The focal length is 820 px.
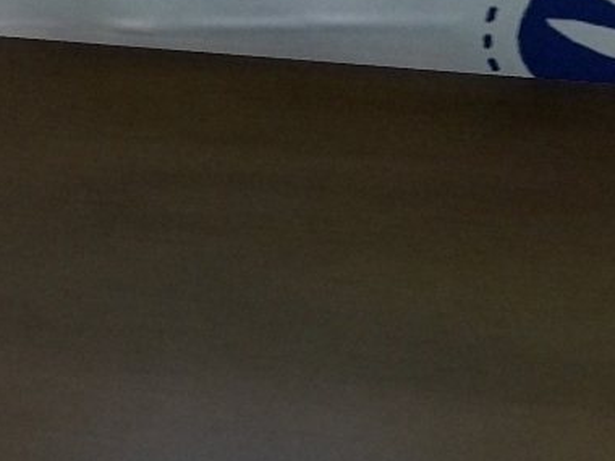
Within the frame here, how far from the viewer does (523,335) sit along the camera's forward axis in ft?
0.95

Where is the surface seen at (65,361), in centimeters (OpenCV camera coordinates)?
(-8.5, 4.6, 29.2)

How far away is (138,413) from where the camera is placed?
0.28 meters

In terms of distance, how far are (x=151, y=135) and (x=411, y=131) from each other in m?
0.11

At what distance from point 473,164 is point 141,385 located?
15.4 centimetres

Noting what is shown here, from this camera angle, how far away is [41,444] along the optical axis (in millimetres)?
276

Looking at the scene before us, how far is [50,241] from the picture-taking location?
1.043ft

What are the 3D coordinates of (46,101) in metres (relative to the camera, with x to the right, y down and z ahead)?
(-0.111, -0.055, 0.355)

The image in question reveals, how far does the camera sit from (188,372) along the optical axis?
28.8 centimetres

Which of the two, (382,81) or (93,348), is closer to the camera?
(93,348)

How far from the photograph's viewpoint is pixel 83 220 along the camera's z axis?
322 mm

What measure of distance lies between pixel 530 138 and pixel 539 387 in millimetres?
108

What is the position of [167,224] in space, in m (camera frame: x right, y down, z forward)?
(-0.054, -0.002, 0.320)

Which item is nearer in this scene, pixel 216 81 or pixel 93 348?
pixel 93 348

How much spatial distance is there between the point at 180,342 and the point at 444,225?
108 millimetres

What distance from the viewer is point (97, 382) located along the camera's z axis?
287 mm

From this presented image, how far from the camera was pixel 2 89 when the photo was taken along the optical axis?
359 millimetres

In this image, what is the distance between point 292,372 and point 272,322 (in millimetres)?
21

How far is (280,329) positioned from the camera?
295 mm

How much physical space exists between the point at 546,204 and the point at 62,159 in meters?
0.20
